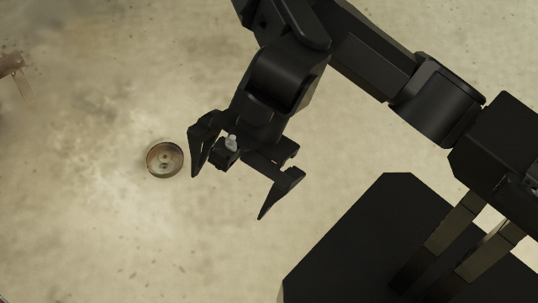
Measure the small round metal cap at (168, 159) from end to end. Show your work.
Real span ≈ 12.9 cm
Opposite edges: (146, 159), (184, 159)
Apparent span = 184 − 146 = 38 px
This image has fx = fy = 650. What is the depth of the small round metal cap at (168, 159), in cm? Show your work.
Distance from the camera = focal length × real span ÷ apparent span = 650 × 12.9 ÷ 38 = 220.7 cm
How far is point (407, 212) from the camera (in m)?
1.993
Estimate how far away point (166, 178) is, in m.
2.241
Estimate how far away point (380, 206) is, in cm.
199.5
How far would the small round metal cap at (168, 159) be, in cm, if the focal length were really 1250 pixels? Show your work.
Distance from the camera = focal length × real span ÷ apparent span = 1250 × 12.9 ÷ 38 = 424.3 cm
